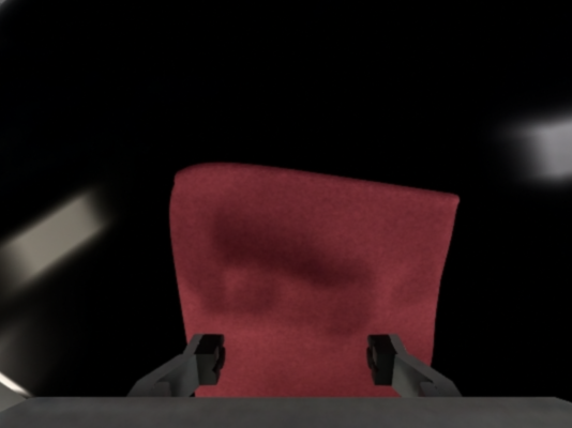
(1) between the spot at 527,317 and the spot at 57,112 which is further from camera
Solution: The spot at 527,317
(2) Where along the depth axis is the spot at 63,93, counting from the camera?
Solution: About 14.2 centimetres
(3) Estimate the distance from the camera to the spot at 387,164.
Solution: About 14.9 centimetres
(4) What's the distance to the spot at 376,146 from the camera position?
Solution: About 14.6 centimetres
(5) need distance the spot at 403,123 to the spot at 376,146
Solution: About 1.7 centimetres
